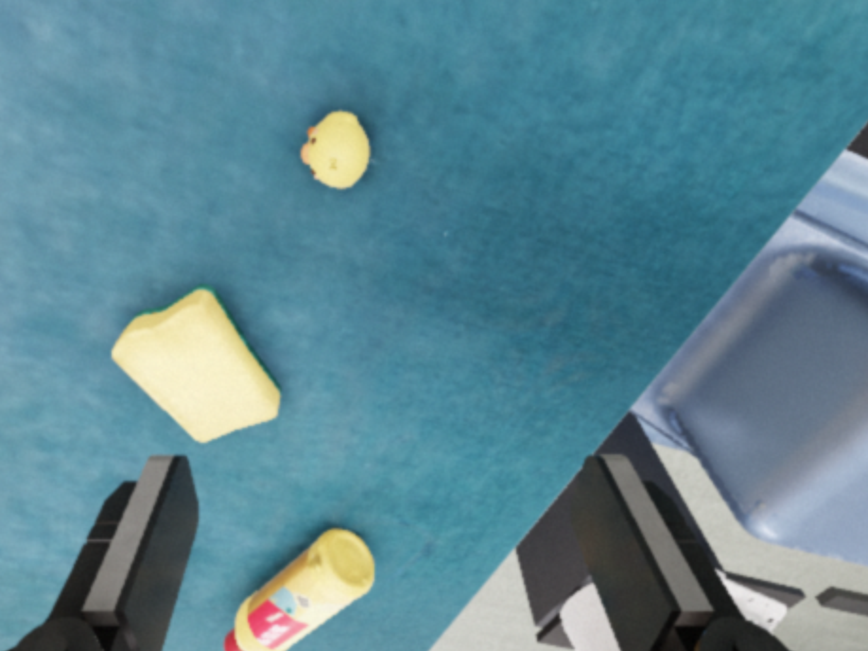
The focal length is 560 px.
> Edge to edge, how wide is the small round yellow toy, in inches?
1.2
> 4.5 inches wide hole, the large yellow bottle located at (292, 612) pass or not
Yes
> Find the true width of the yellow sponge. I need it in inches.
2.9
